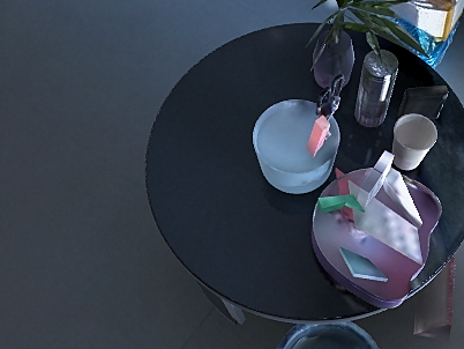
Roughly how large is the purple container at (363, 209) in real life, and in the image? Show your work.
Actual size ≈ 24.4 cm
Edges: (340, 285), (403, 175)
Size in the image = √((403 - 340)² + (285 - 175)²) = 127 px
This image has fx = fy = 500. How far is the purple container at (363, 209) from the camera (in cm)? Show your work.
Depth = focal length · actual size / size in the image = 500 · 24.4 / 127 = 96.1 cm
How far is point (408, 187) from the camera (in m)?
1.01
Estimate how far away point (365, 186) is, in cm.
90.2
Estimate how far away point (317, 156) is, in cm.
97.8
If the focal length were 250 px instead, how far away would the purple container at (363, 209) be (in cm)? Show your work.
Depth = focal length · actual size / size in the image = 250 · 24.4 / 127 = 48.0 cm
